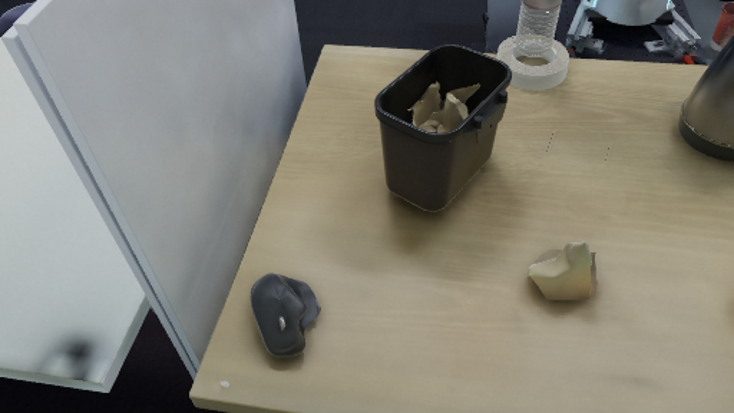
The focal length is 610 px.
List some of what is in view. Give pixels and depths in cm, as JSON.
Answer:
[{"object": "black computer mouse", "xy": [283, 327], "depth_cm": 71.6}, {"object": "black bin", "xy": [436, 174], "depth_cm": 80.3}, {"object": "crumpled paper", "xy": [577, 276], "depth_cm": 74.4}, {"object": "clear water bottle", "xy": [539, 20], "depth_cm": 100.4}]

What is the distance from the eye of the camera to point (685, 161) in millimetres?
924

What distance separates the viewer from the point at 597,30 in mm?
1325

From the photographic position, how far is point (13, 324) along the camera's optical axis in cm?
78.5

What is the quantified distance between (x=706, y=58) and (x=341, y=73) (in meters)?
0.77

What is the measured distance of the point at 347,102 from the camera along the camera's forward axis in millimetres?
1063

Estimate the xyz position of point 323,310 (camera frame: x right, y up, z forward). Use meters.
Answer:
(-0.056, -0.133, 0.776)

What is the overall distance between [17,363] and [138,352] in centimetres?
98.5

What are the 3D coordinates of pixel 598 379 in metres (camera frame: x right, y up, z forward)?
(0.266, -0.198, 0.695)

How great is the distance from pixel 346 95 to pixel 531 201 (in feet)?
1.27

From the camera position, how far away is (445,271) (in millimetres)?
807

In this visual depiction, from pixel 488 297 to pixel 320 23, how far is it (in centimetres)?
227.5

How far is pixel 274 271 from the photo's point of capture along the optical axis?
82.1 cm

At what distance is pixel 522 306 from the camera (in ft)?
2.51

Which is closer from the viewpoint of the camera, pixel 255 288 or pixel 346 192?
pixel 255 288

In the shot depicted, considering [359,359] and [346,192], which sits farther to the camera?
[346,192]

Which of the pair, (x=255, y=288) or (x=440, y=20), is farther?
(x=440, y=20)

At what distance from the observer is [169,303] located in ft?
2.38
